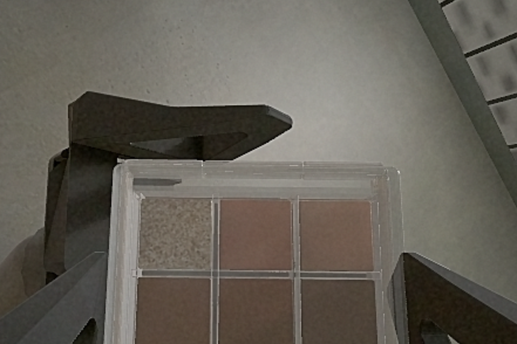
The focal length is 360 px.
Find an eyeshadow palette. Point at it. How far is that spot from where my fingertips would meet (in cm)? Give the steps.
Where the fingertips would meet: pixel (252, 271), depth ≈ 8.8 cm
Eyeshadow palette: pixel (297, 259), depth ≈ 8.4 cm
Ahead = object depth − fingertip depth = 8.4 − 8.8 = -0.4 cm
Right of the fingertips ≈ 1.0 cm
Down from the fingertips ≈ -0.3 cm
Distance = √(ahead² + right² + down²) = √((-0.4)² + 1.0² + (-0.3)²) = 1.1 cm
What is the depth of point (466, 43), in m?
1.241
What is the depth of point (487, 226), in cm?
143.6
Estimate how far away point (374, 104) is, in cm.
123.6
